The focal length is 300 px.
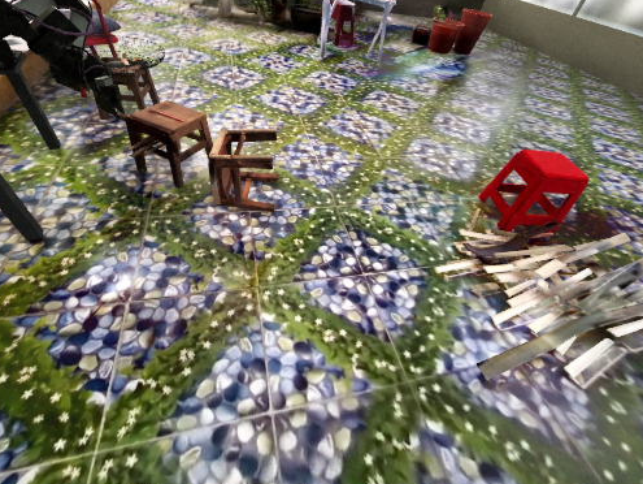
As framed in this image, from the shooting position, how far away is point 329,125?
194.3 centimetres

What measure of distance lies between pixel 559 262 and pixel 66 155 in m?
2.21

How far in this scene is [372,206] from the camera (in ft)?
4.67

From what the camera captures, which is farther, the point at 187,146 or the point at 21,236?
the point at 187,146

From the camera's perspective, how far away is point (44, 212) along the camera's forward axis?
1.13 metres

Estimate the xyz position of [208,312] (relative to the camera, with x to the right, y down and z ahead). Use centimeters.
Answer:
(-36.0, 22.5, 93.8)

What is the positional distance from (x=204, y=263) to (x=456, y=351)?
91.1 cm

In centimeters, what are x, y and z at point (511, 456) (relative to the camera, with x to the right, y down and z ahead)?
(49.6, 55.9, 77.3)

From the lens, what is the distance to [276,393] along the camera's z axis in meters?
0.80

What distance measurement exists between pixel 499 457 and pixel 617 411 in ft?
1.48

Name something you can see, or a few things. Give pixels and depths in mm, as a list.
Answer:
- red plastic stool (556, 169): 1255 mm

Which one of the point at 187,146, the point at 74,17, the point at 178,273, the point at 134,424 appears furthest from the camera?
the point at 187,146

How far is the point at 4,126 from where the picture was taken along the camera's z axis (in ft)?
4.84

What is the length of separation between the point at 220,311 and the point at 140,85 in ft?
5.12

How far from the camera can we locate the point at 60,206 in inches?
45.79

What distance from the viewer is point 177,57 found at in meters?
2.43

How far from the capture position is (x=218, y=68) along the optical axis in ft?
7.85

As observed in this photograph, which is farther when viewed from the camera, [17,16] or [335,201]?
[335,201]
